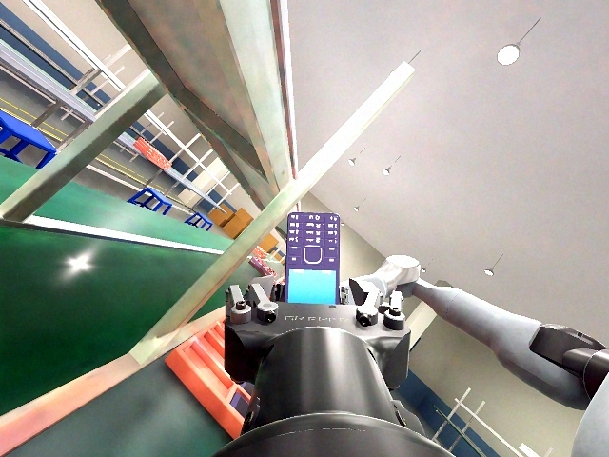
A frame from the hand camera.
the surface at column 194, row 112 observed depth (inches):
20.4
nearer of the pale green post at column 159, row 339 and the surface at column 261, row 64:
surface at column 261, row 64
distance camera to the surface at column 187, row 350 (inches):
21.0
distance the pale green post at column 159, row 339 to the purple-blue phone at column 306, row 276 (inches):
15.0
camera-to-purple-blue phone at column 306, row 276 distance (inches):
9.1
